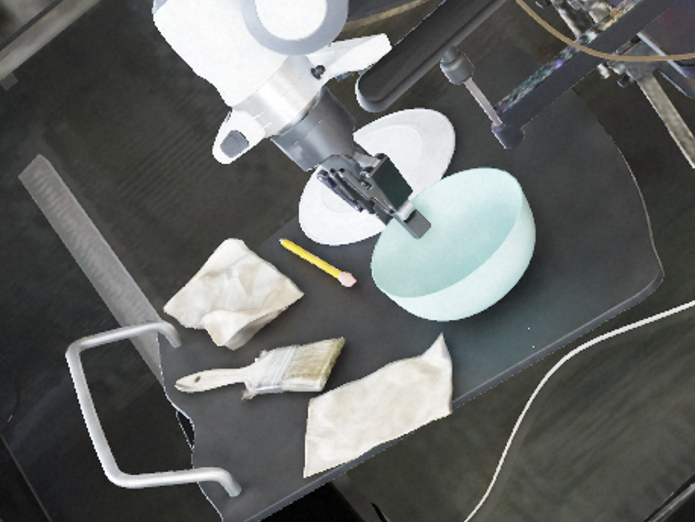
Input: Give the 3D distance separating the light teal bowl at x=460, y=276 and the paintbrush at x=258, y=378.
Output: Approximately 0.8 ft.
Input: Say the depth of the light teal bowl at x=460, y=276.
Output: The light teal bowl at x=460, y=276 sits about 11.5 ft away.
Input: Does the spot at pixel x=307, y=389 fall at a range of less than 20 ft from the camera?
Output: yep
